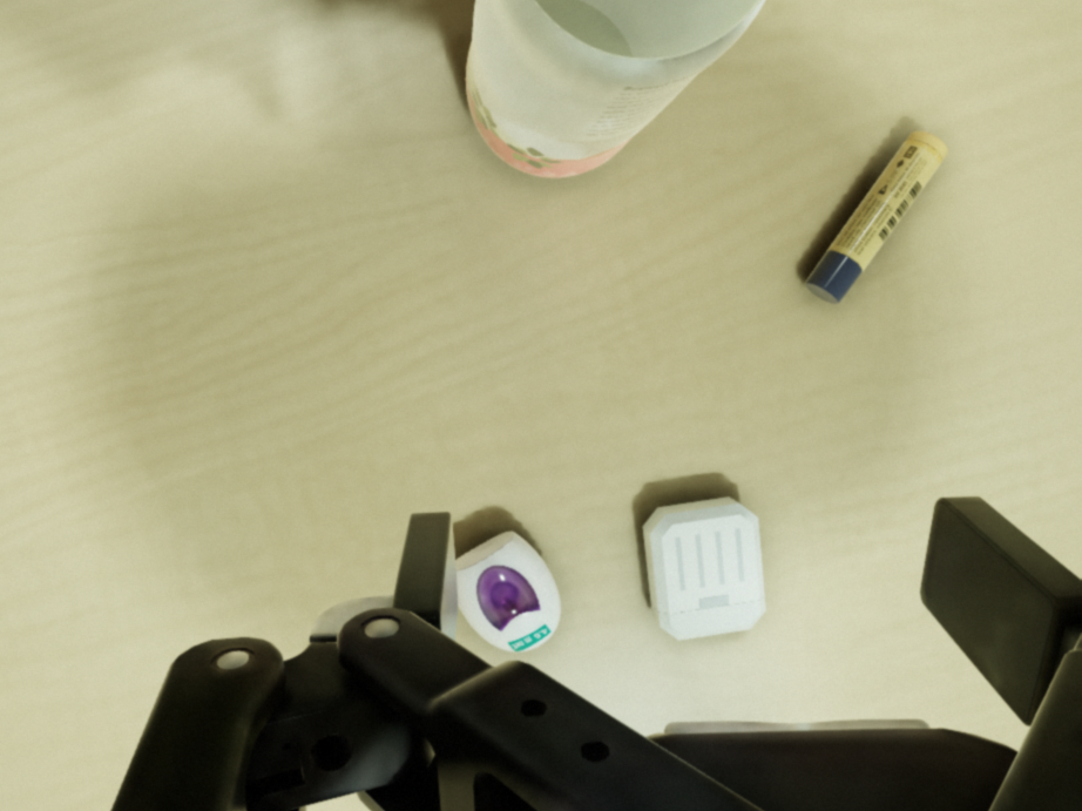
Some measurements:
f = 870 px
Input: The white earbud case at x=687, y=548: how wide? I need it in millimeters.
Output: About 45 millimeters across.
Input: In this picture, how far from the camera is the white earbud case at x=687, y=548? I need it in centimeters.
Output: About 34.4 centimeters from the camera.
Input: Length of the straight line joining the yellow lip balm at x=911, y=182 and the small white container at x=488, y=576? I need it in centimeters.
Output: That's roughly 21.9 centimeters.
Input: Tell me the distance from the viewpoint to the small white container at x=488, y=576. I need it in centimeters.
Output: I'd estimate 34.2 centimeters.
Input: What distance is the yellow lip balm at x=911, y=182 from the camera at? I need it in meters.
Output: It's roughly 0.327 meters from the lens.
